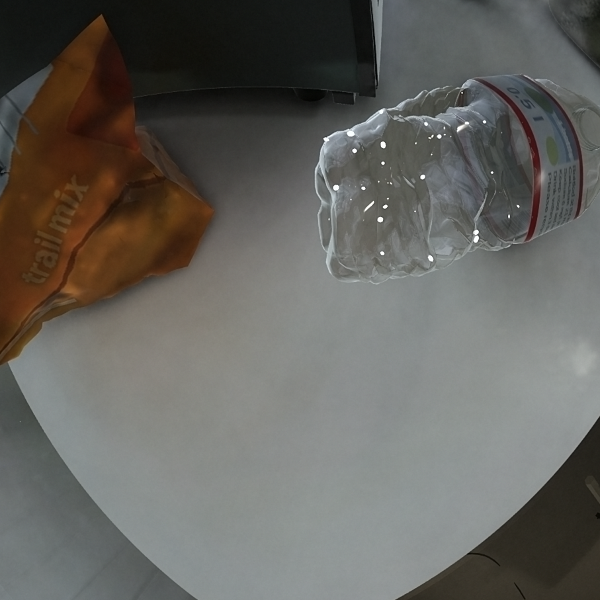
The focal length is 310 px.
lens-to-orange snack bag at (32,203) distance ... 8.3 centimetres
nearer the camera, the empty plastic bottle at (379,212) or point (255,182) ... the empty plastic bottle at (379,212)
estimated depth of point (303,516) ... 13.0 centimetres
